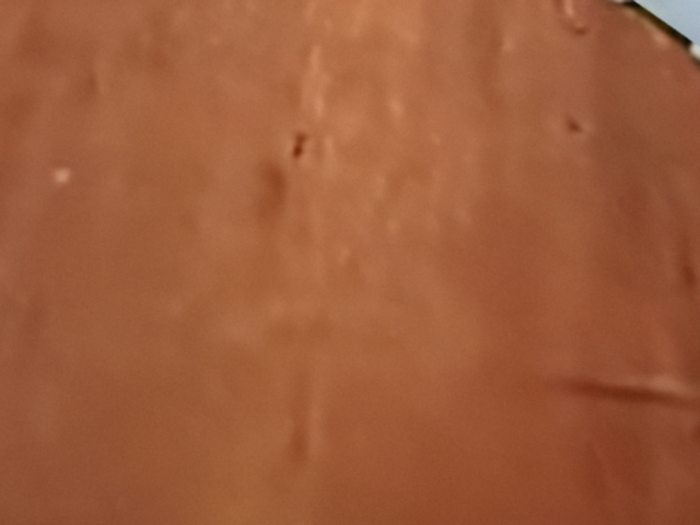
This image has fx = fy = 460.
Input: Depth reading at point (104, 226)? No need to be exact.
Output: 0.12 m, roughly.
Input: Compute the depth of point (482, 428) in camera coordinates. No need to be exact.
Output: Roughly 0.11 m.
Input: Checking: how far is point (197, 133) from my camera right now? No need to be exact.
Output: It's about 0.13 m away.
Input: What is the depth value of point (606, 11)? No need to be exact.
Output: Approximately 0.13 m.
Input: How far away from the viewer does point (556, 108) sit? No need to be exact.
Output: About 0.13 m.
Input: Length of the straight line joining point (222, 8) and point (606, 11)? No need to be exact.
Output: 0.11 m
Input: Using depth, how far is point (556, 108) from point (104, 226)? No need to be exact.
Output: Straight line: 0.13 m.
Input: Find the distance between point (482, 428) and point (572, 154). No need to be exact.
Output: That's roughly 0.07 m.
